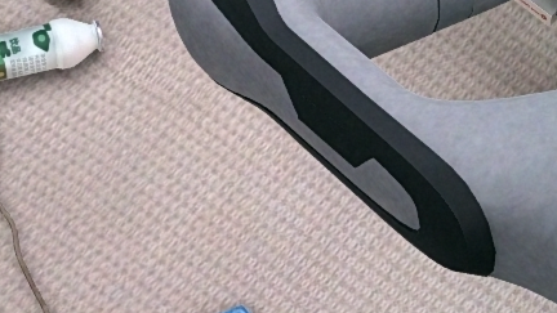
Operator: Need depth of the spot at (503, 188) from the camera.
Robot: approx. 1.00 m
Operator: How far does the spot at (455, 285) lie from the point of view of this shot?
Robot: approx. 1.74 m
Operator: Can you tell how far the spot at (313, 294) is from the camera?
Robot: approx. 1.73 m
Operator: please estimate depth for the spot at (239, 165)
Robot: approx. 1.77 m
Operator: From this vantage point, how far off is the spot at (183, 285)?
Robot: approx. 1.73 m
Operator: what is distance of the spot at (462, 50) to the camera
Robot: approx. 1.82 m
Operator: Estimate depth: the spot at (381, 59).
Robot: approx. 1.81 m
